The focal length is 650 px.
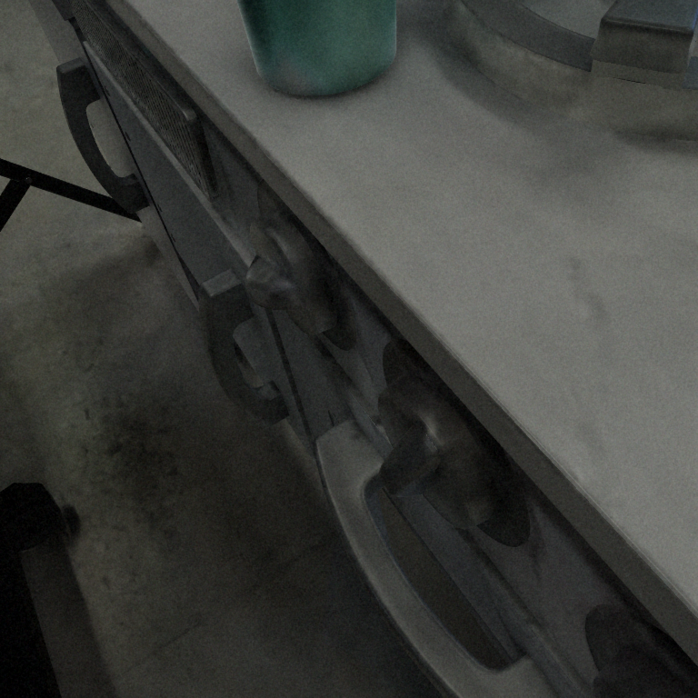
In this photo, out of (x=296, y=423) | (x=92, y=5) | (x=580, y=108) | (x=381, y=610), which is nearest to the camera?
(x=580, y=108)

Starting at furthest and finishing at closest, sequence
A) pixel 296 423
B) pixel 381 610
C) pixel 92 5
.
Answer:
pixel 296 423, pixel 92 5, pixel 381 610

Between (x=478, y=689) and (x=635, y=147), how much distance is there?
0.149m

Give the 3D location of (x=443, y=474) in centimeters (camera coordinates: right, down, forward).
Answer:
(2.2, 2.9, 14.8)

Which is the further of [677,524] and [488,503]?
[488,503]

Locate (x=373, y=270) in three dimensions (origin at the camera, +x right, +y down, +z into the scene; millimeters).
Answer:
(5, -16, 130)

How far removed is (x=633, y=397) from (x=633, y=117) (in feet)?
0.233

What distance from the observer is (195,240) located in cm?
38.1

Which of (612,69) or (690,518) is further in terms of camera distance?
(612,69)

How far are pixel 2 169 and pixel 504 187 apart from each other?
0.634 metres

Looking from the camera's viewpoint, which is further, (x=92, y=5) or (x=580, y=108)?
(x=92, y=5)

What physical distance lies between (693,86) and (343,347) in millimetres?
118

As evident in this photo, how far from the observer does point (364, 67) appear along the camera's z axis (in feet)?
0.535

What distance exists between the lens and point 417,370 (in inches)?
6.09

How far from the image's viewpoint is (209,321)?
1.006ft

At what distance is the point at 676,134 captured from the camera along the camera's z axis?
142 mm

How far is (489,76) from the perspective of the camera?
0.536ft

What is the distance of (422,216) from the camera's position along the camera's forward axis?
0.137 metres

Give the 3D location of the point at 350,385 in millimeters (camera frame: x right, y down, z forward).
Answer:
(0, 13, 224)

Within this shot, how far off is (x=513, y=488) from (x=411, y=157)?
0.077 meters

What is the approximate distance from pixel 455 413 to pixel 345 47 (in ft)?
0.299

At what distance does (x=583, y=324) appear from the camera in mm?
116

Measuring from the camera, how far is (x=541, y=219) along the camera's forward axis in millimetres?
133
